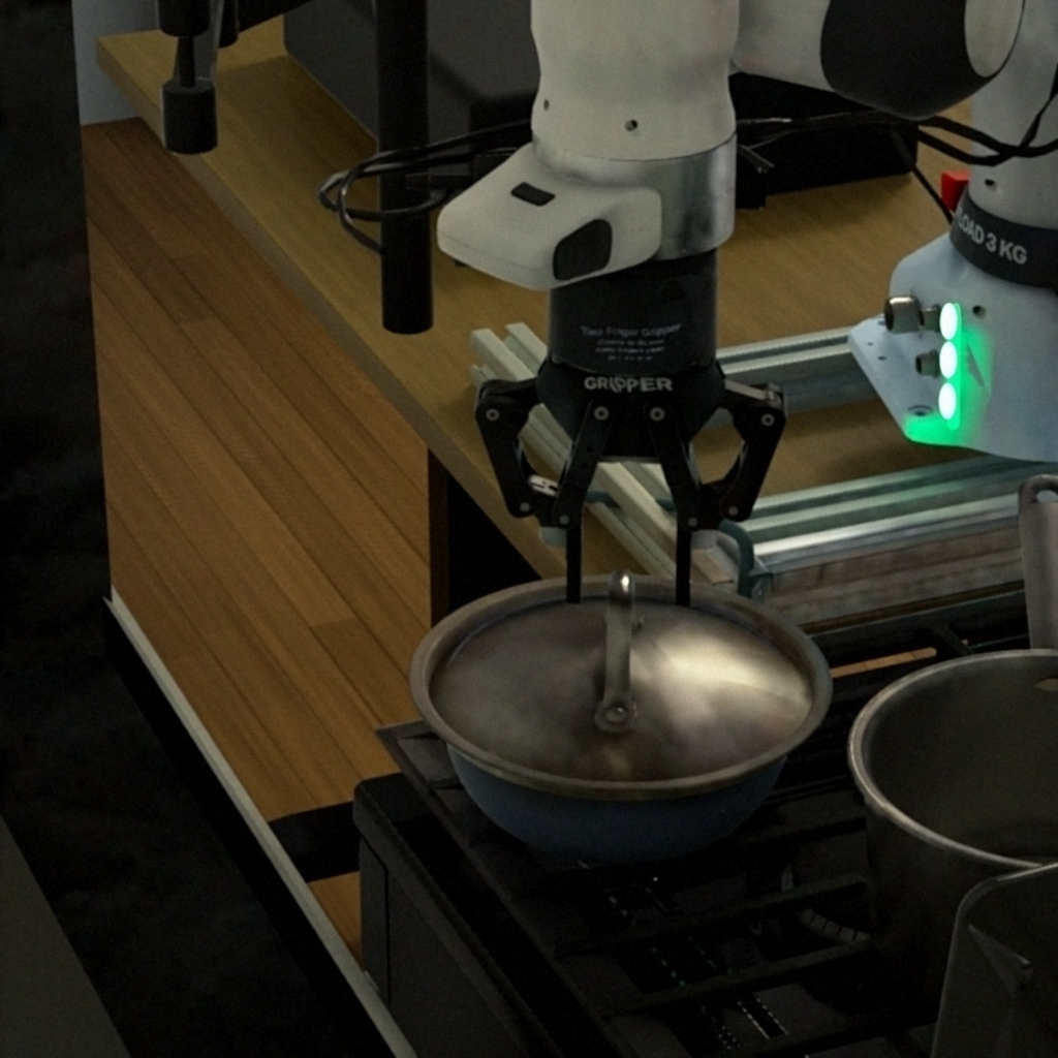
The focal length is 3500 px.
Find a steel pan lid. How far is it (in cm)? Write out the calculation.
Location: (541, 702)
Edges: (408, 685), (832, 685)
Span in the image = 832 − 408 = 424 px
Real span ≈ 19.6 cm
Depth = focal length × real span ÷ span in the image = 3500 × 19.6 ÷ 424 = 161.8 cm
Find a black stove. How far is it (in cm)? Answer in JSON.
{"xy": [594, 979], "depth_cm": 153.4}
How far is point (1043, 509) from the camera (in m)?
1.696
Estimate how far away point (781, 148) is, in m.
2.577
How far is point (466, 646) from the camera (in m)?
1.655
